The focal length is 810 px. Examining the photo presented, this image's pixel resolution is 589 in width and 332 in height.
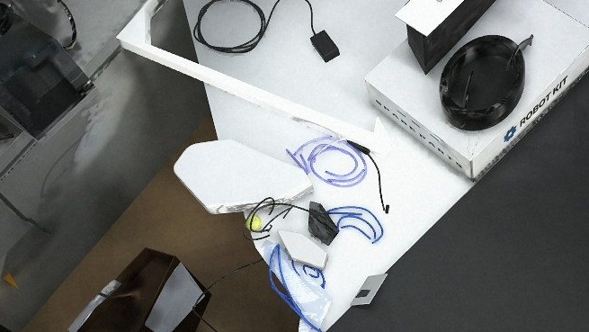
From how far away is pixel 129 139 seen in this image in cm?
255.0

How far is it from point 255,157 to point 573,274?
74.5cm

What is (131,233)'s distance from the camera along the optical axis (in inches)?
108.78

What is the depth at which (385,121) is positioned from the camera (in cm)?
191.2

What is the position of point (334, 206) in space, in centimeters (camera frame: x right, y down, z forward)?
(9.0, 9.2, 183.6)

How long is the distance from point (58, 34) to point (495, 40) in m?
1.172

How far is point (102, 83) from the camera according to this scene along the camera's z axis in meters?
2.240

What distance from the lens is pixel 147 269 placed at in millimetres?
2381

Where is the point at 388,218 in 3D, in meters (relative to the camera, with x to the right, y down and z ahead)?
(0.208, 0.116, 1.792)

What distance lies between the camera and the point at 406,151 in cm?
186.0

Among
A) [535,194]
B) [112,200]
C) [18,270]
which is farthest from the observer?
[112,200]

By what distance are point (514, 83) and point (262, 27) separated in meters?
0.715

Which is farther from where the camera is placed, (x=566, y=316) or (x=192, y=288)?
(x=192, y=288)

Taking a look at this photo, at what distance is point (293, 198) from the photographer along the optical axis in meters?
1.851

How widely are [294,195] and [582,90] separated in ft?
2.260

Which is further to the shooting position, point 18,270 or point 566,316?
point 18,270

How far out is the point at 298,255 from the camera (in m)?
1.766

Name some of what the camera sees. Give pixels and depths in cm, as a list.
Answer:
- light grey block (292, 242): 178.2 cm
- large white slab (246, 177): 187.2 cm
